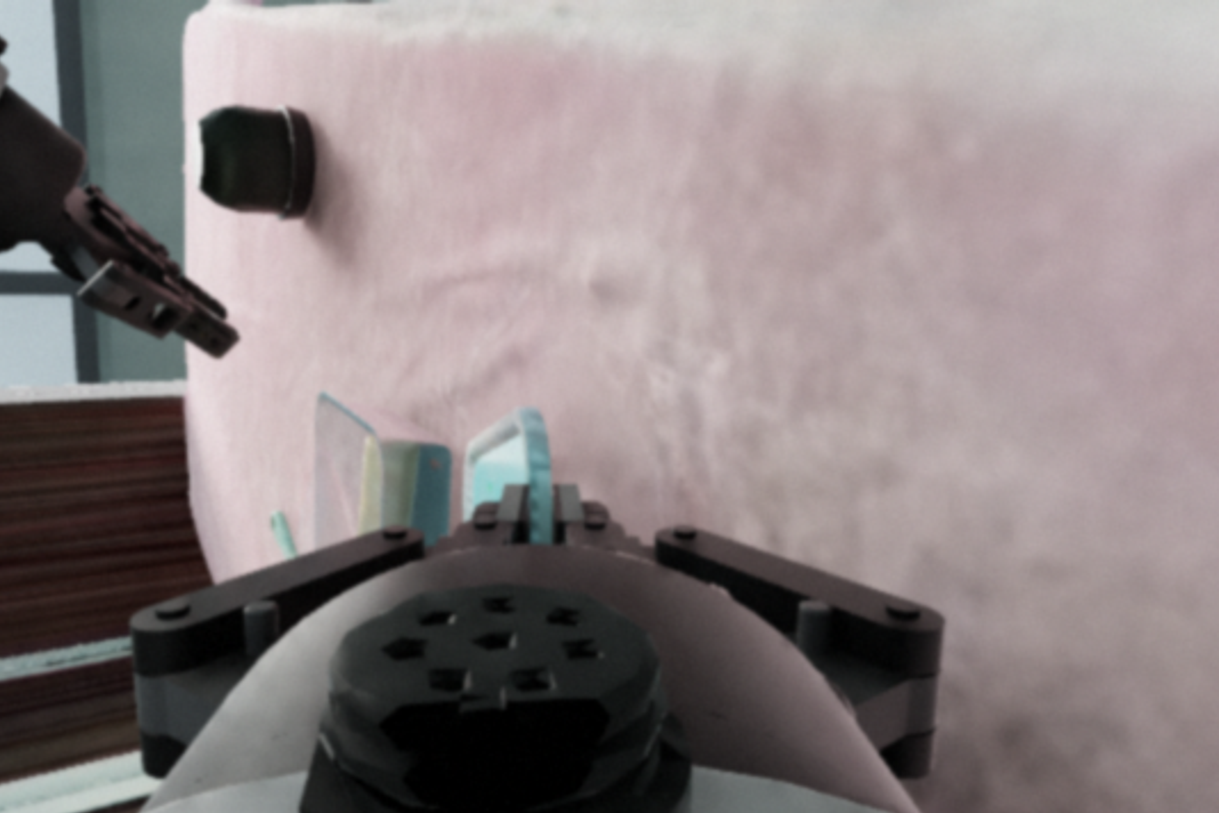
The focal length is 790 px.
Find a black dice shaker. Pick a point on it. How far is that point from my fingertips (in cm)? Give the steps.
Where the fingertips would meet: at (540, 528), depth ≈ 20.6 cm
Black dice shaker: at (256, 158), depth ≈ 54.7 cm
Forward = object depth - fingertip depth = 54.7 - 20.6 = 34.1 cm
Right of the fingertips ≈ -19.9 cm
Down from the fingertips ≈ -20.5 cm
Straight-line distance = √(forward² + right² + down²) = √(34.1² + (-19.9)² + (-20.5)²) = 44.5 cm
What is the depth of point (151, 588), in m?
1.26
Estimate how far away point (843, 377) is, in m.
0.20
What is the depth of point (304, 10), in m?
0.58
